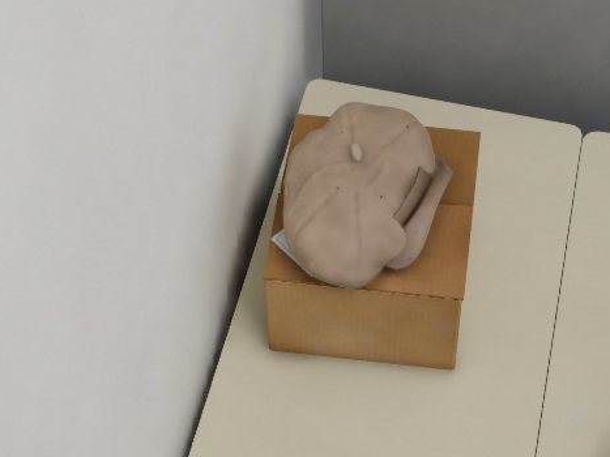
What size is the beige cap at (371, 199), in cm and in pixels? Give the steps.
True size ≈ 17.6 cm
Edges: (287, 165), (431, 223)
Apparent size = sqrt((431 - 287)^2 + (223 - 165)^2) = 155 px
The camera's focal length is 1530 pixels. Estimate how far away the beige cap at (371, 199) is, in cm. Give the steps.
Depth = focal length * true size / apparent size = 1530 * 17.6 / 155 = 173.7 cm
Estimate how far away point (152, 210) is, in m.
1.468
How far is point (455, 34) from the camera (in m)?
2.080
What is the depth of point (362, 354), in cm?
181.8
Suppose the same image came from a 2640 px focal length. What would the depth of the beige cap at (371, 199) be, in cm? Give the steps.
Depth = focal length * true size / apparent size = 2640 * 17.6 / 155 = 299.8 cm
